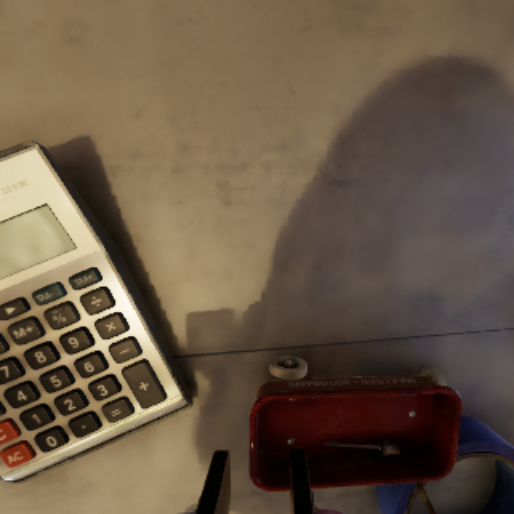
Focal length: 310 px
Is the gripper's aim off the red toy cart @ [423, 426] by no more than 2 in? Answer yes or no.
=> No
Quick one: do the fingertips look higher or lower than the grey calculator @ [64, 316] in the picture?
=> Lower
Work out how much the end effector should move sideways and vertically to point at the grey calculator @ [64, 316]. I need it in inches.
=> Left: 3.7 in, then up: 2.5 in
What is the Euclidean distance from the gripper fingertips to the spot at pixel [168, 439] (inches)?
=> 2.8 in
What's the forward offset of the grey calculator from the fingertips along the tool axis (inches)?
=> 0.7 in
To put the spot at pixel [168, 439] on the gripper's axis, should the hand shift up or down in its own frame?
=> Down
